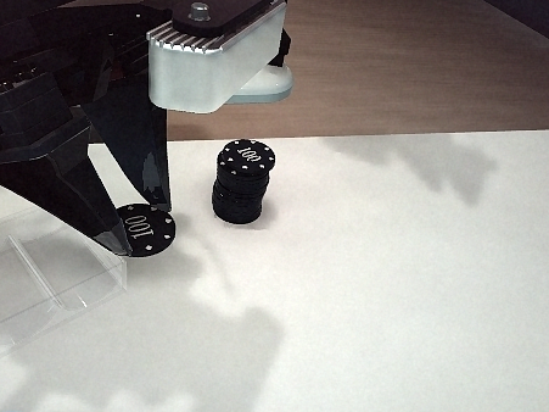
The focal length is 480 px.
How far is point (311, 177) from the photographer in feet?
1.38

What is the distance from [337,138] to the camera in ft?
1.57

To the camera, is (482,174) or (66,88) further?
(482,174)

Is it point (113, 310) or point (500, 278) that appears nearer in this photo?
point (113, 310)

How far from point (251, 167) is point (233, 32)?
0.18m

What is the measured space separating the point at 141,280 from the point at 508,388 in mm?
234

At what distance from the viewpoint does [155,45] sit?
14.2cm

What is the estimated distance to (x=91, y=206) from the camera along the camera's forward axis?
0.683 ft

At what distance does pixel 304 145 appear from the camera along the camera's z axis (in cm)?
45.8

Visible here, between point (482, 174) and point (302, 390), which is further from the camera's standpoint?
point (482, 174)

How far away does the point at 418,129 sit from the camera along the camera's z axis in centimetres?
208.6

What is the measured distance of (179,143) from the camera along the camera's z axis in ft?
1.40

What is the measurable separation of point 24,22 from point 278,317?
21.1cm

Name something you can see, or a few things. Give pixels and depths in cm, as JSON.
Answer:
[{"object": "black chip", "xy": [242, 152], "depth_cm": 34.2}]

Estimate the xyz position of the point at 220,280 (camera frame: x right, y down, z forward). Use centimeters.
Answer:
(-3.6, 5.0, 31.6)

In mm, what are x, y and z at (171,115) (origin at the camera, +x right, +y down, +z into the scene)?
(-406, -356, 1856)

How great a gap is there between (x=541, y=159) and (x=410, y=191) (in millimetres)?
185

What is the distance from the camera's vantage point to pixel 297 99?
2.12 m
